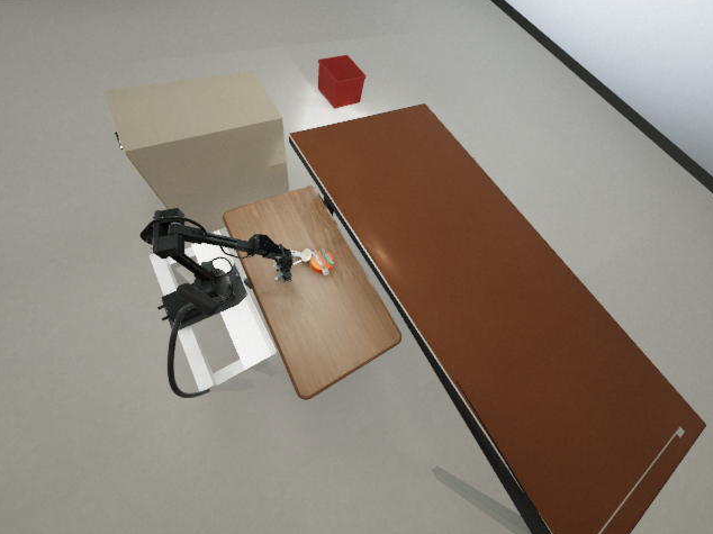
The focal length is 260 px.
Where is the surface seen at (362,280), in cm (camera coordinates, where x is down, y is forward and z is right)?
(5.2, 101.1, 2.3)

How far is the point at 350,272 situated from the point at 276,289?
279mm

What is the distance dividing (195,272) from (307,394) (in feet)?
1.600

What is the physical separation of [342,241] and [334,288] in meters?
0.205

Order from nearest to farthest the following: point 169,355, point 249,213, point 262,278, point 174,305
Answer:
point 169,355, point 174,305, point 262,278, point 249,213

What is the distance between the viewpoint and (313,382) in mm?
837

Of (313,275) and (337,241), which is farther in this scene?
(337,241)

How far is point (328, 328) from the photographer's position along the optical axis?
91.5cm

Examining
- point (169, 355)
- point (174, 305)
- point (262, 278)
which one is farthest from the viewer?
point (262, 278)

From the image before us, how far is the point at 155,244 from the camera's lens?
53.9 cm

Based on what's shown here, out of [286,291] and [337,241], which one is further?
[337,241]

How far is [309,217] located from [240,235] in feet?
0.905

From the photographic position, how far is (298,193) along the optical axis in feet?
3.682

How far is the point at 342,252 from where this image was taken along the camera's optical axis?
1.045 metres

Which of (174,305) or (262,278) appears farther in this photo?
(262,278)

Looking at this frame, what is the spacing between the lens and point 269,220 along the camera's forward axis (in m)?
1.045

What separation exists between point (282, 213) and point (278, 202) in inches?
2.08

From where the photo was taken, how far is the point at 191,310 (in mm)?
812

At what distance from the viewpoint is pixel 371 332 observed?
3.072 ft

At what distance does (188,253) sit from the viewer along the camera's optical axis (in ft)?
3.256

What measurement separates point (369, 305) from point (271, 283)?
0.361 m

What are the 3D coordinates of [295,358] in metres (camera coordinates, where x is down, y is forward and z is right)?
(0.295, 0.857, -0.199)

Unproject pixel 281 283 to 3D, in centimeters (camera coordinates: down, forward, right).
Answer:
(6.1, 95.0, -26.9)
